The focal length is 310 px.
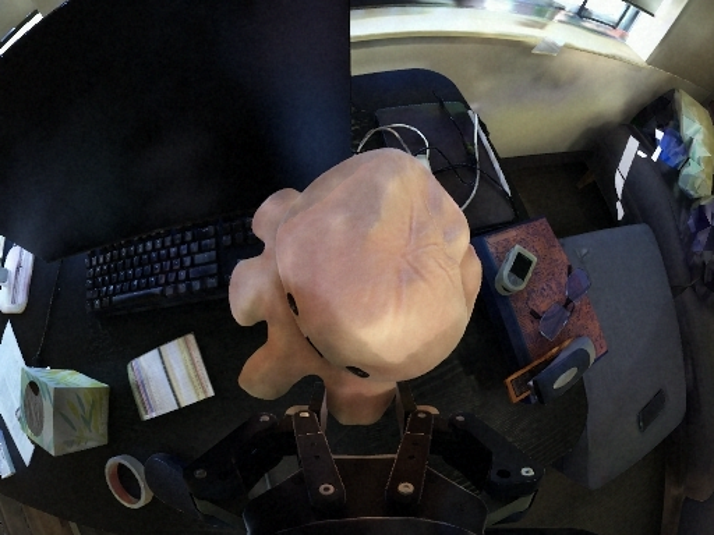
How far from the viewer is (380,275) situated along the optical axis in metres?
0.11

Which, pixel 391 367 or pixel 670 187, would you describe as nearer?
pixel 391 367

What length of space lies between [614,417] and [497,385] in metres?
0.66

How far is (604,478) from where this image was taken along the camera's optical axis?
0.56 m

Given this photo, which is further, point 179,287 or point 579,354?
point 179,287

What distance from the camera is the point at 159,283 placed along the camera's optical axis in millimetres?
396

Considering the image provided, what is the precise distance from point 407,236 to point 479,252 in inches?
12.22

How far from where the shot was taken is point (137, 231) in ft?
1.14

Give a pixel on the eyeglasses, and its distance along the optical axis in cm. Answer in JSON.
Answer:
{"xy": [576, 290], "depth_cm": 36.1}

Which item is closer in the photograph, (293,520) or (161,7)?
(293,520)

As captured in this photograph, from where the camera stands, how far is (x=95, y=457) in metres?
0.34

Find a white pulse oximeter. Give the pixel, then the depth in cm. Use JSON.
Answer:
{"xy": [512, 277], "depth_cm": 34.6}

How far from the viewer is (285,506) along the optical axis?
79 millimetres

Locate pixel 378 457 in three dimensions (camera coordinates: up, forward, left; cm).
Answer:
(-7.7, 10.8, -0.9)

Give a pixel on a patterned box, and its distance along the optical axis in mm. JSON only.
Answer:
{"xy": [46, 407], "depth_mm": 247}

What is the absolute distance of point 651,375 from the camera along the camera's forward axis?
0.63m

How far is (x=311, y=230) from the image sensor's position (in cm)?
12.1

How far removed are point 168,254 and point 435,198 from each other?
427 millimetres

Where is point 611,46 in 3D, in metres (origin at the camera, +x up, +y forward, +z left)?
(0.761, 0.605, -0.877)

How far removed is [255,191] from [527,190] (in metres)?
1.38

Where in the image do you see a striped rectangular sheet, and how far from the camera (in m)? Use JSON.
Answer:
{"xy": [163, 378], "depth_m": 0.387}
